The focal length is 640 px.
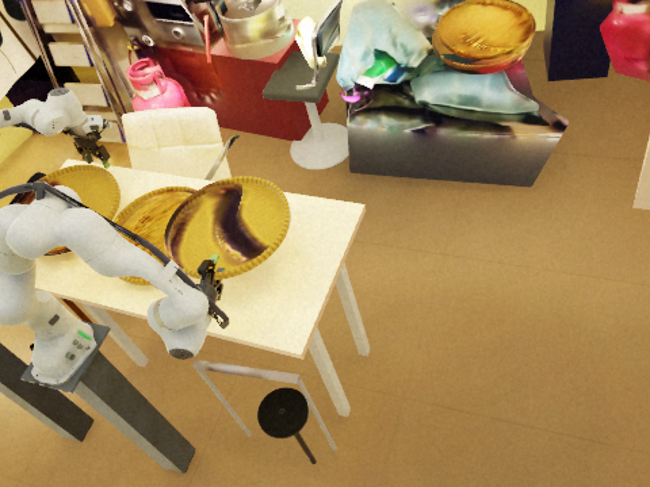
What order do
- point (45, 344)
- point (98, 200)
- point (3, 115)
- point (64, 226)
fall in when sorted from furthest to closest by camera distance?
point (98, 200) → point (3, 115) → point (45, 344) → point (64, 226)

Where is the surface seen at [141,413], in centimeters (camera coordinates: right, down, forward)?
(-69.5, 63.9, 242.7)

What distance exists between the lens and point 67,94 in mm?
2283

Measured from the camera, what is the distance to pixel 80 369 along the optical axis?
2030 mm

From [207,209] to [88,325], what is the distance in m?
0.55

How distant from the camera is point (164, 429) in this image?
259.2 cm

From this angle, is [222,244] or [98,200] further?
[98,200]

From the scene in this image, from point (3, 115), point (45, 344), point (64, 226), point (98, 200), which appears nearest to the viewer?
point (64, 226)

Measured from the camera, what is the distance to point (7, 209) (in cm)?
164.5

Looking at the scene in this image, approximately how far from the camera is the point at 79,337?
2034mm

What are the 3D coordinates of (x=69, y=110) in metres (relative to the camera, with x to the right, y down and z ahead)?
(-0.914, -0.475, 2.306)

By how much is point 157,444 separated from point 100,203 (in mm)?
977

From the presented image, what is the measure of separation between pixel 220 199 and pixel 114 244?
2.143 ft

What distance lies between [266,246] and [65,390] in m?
0.76

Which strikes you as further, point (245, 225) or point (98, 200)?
point (98, 200)

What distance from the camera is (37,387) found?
268.1cm

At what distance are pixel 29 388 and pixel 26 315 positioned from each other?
101.3 cm

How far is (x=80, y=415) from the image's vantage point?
295.4 centimetres

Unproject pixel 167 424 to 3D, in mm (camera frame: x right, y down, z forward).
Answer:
(-643, 731, 2605)

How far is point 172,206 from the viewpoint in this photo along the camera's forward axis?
236.2 cm

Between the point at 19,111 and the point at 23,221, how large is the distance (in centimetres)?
93.4

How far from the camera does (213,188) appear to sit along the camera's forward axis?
7.292 feet

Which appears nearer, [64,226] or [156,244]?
[64,226]
